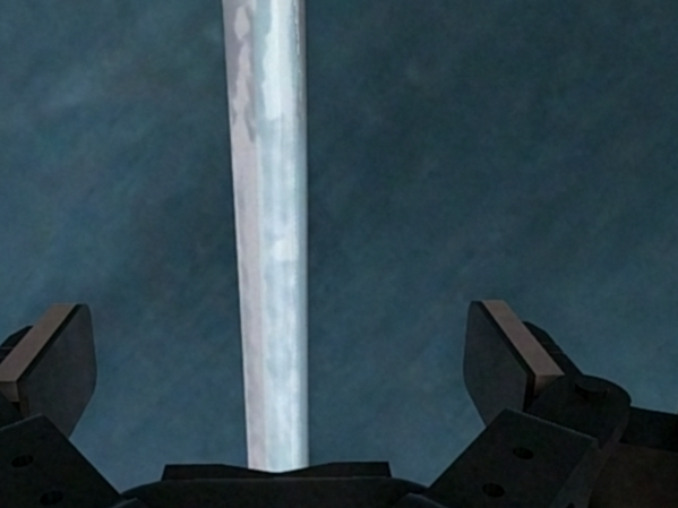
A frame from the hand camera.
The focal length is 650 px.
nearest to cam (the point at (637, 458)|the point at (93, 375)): The point at (637, 458).
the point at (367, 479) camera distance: 86 mm.
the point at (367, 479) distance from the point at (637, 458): 45 mm.
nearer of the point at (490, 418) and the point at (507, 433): The point at (507, 433).
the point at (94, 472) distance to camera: 76 mm.
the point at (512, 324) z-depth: 134 mm.
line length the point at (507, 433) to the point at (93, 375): 98 mm.
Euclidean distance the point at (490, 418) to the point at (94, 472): 84 mm.
